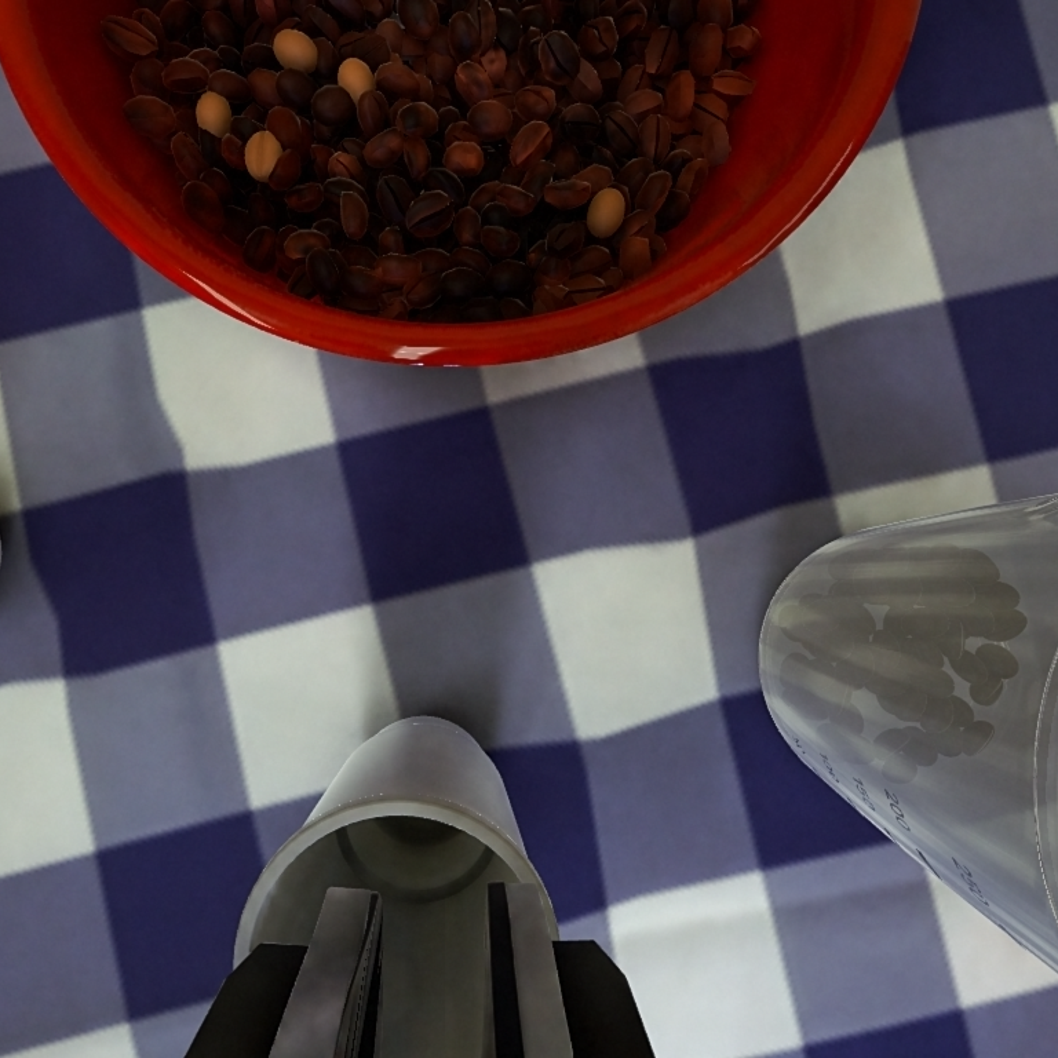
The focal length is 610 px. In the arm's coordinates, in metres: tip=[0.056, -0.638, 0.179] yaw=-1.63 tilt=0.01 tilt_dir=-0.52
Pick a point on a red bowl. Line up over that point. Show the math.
Red bowl: pixel (787, 164)
Going straight down, the gripper lands at: (443, 747)
Error right in the image ≈ 0.060 m
Error up in the image ≈ 0.116 m
Image right, in the arm's axes = (cos(yaw), sin(yaw)) = (cos(-1.63), sin(-1.63)) = (-0.059, -0.998)
Image up, in the arm's axes = (-sin(yaw), cos(yaw)) = (0.998, -0.059)
Move = error right × image right + error up × image up = 0.060 × (-0.059, -0.998) + 0.116 × (0.998, -0.059) = (0.112, -0.067) m
Goal = tip + move = (0.056, -0.638) + (0.112, -0.067) = (0.168, -0.705) m
Distance to move = √(0.112² + (-0.067)²) = 0.131 m
Lined up before moving (within 0.02 m)? 0.131 ≥ 0.02, so no
